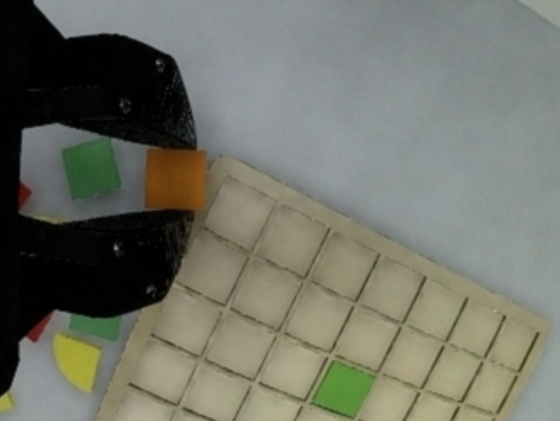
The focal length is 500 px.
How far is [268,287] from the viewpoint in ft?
0.780

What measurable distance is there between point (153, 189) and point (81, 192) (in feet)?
0.148

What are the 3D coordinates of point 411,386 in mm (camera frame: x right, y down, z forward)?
(69, 95, 249)

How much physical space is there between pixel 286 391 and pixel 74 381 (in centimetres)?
10.8

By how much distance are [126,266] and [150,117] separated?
47 millimetres

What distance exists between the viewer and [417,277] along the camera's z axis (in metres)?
0.249

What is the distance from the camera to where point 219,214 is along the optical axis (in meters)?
0.233

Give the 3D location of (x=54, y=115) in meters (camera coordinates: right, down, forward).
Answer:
(-0.053, -0.021, 0.106)

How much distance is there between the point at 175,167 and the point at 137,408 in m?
0.123

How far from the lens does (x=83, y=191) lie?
222mm

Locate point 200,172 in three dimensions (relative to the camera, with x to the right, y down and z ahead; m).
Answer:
(-0.033, -0.016, 0.206)

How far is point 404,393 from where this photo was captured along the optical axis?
0.825 ft

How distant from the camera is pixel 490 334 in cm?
25.8

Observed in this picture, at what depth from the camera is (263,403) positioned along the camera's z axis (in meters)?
0.240

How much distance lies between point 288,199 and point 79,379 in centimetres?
13.8

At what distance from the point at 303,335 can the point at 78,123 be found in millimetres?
152

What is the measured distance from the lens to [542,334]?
0.855 feet

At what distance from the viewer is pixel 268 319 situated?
238mm
